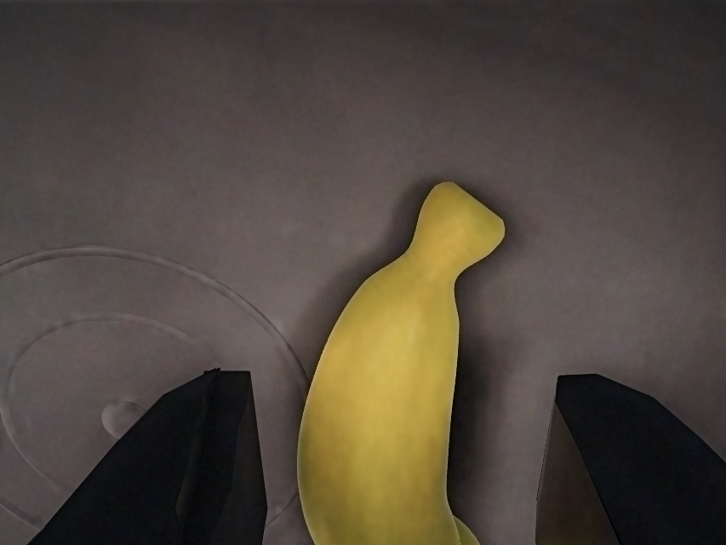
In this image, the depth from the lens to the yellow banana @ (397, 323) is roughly 2.9 in.
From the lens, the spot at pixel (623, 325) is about 3.5 in away.
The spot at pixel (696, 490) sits 2.2 in from the camera.
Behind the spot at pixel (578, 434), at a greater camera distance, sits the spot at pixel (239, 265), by 0.9 in.
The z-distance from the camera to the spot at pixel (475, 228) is 2.8 in.
